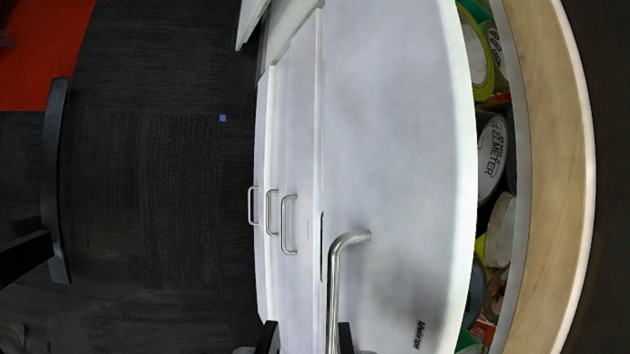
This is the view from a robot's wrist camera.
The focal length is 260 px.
As seen by the hand camera, should the hand move up or down to line up on the white drawer at column 306, row 102?
Answer: up
As seen by the hand camera, should the hand move up or down to line up on the spot at column 515, row 251?
Answer: up
As seen by the hand camera, should the hand move up or down to line up on the spot at column 337, row 6?
Answer: up
As seen by the hand camera, should the hand move up or down to line up on the spot at column 297, row 127?
Answer: up
Which way is the spot at column 337, row 6 from the fingertips, left or right, and how far? Don't use digits.
Answer: right by two centimetres
Give the horizontal offset in the image from the fingertips to the spot at column 515, row 251. Don't use digits.
Answer: right by fifteen centimetres
Would the gripper have to move left or right to meet the spot at column 297, row 127?
Answer: left
